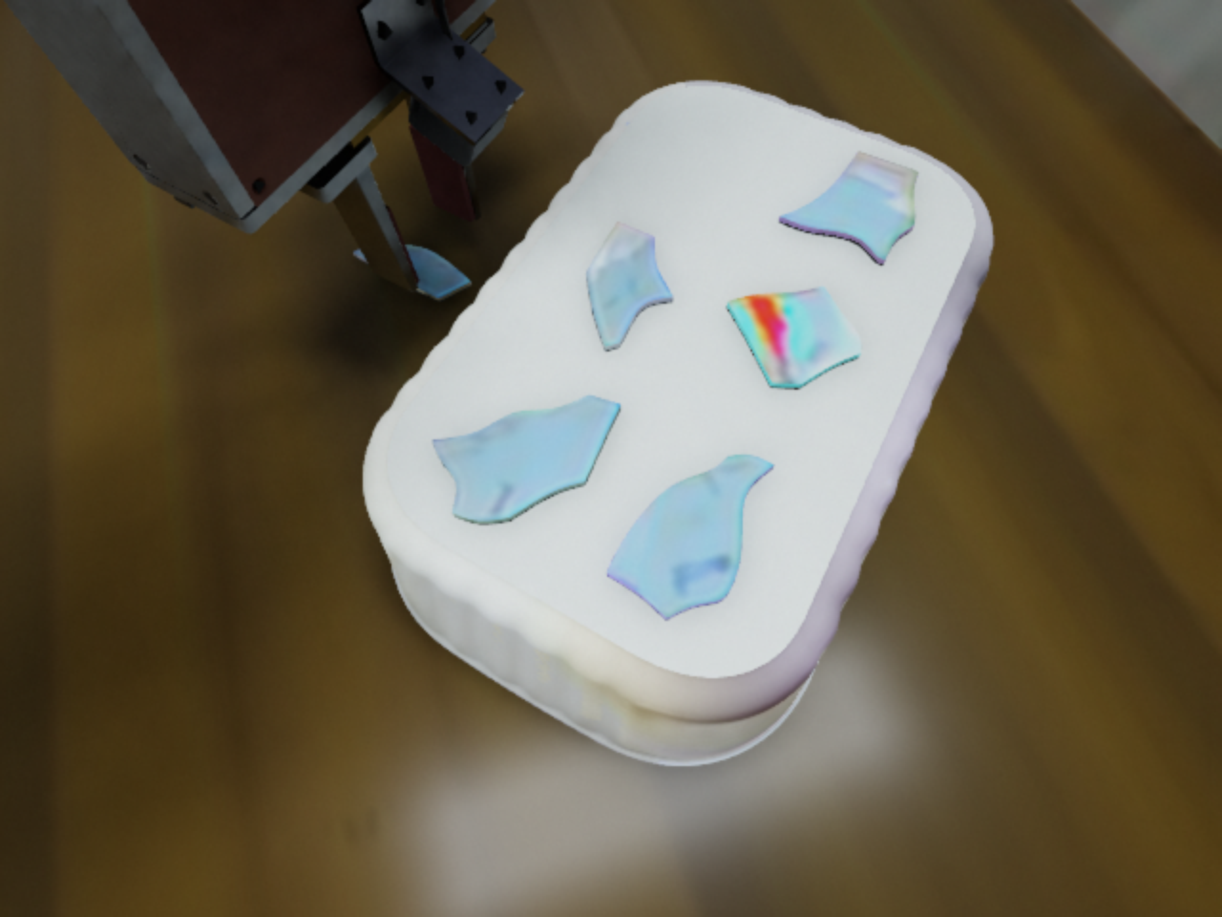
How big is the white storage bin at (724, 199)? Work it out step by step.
True span ~ 23.5 cm
Opposite edges: (522, 697), (815, 111)
Span in the image = sqrt((815 - 522)**2 + (697 - 111)**2) = 655 px
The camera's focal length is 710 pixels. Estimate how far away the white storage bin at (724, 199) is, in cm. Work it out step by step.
Depth = focal length * true span / span in the image = 710 * 23.5 / 655 = 25.5 cm
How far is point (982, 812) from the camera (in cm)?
22.8
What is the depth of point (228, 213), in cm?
19.6
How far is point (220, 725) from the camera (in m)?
0.241
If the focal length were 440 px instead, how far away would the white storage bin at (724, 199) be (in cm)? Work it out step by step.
Depth = focal length * true span / span in the image = 440 * 23.5 / 655 = 15.8 cm
